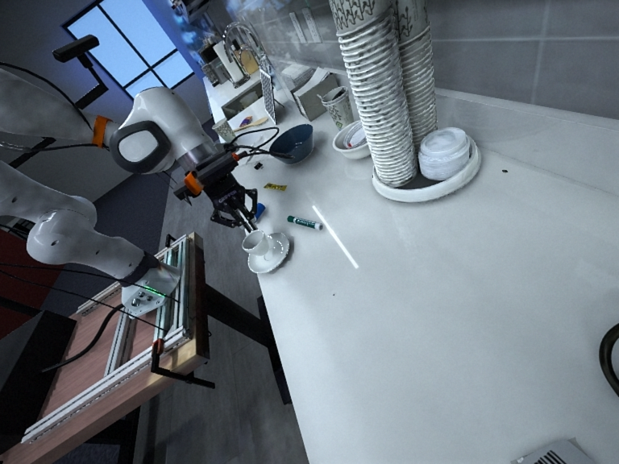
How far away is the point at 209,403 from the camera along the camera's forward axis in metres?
1.412

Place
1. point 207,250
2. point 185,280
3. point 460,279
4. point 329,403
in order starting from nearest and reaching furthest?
1. point 329,403
2. point 460,279
3. point 185,280
4. point 207,250

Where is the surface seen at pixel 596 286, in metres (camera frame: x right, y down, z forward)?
(0.371, 0.071, 0.324)

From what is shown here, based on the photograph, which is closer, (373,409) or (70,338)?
(373,409)

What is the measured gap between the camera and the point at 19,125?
44.8 centimetres

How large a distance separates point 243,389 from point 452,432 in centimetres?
135.1

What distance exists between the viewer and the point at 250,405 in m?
1.300

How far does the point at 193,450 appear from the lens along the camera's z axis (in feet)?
4.224

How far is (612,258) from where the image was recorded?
1.096 feet

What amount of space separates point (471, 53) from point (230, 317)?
43.49 inches

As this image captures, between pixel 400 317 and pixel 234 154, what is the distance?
0.419 m

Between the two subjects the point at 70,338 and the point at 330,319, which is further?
the point at 70,338

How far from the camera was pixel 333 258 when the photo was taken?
0.549m

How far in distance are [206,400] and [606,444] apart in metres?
1.656

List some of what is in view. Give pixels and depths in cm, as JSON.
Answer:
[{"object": "round whitish container", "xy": [444, 150], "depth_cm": 48.7}, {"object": "paper cup", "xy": [338, 110], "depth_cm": 80.2}, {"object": "black cable", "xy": [604, 350], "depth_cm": 25.0}, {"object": "white small cup", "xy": [258, 246], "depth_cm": 56.0}, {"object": "round tray", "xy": [429, 190], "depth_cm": 50.9}]

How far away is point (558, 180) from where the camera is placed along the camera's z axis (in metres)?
0.432

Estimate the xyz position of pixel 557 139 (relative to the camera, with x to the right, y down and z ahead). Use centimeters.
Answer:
(40.0, -14.9, 40.4)

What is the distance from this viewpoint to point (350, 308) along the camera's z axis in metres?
0.458
